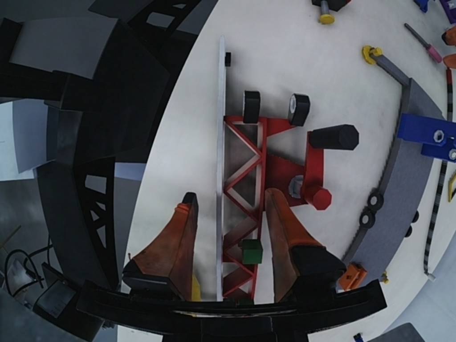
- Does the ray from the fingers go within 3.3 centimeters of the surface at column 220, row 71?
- no
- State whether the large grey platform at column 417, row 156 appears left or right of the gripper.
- right
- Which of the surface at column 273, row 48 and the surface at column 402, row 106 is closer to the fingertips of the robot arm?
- the surface at column 273, row 48
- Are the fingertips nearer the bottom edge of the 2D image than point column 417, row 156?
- yes
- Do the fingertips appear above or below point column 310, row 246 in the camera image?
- above
